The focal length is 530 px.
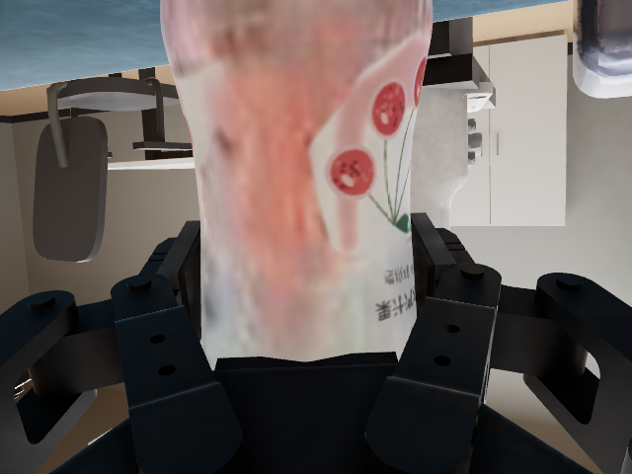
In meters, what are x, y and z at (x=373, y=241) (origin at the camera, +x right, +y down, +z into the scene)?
(0.013, 0.001, 0.123)

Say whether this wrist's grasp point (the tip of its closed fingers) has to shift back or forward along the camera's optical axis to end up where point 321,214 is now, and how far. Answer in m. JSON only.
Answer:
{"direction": "back", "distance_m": 0.038}

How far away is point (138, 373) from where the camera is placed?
0.077 m

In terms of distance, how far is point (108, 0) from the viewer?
0.808ft

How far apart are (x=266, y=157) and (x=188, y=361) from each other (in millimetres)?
52

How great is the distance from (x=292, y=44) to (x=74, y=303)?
6.9cm

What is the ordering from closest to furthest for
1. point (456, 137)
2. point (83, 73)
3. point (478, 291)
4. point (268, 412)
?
point (268, 412)
point (478, 291)
point (83, 73)
point (456, 137)

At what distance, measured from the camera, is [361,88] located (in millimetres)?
114

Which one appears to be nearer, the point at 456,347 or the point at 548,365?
the point at 456,347

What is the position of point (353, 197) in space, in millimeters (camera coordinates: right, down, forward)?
(8, -9, 119)

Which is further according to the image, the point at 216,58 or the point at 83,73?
the point at 83,73

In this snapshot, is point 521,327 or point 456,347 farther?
point 521,327

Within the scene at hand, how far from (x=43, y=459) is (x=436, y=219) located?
0.397 metres

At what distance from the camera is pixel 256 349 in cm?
12.1

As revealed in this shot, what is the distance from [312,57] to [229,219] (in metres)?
0.041

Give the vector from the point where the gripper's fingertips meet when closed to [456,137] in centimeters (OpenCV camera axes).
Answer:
(12.2, -8.8, 29.2)

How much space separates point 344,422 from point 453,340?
22 millimetres

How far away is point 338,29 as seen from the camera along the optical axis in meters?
0.108

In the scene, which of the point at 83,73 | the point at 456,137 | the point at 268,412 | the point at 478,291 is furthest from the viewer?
the point at 456,137

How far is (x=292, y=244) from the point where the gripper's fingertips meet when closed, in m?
0.038

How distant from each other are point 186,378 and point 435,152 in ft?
1.304

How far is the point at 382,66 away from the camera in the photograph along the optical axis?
11.5 cm

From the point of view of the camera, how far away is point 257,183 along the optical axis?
117 millimetres

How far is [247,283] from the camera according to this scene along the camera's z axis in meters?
0.121

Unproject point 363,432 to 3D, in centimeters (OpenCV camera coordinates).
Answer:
(0.7, 2.7, 7.3)

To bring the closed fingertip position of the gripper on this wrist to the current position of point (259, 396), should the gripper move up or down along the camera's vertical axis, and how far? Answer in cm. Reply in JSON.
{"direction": "down", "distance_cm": 2.0}

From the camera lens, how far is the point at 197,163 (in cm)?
13.1
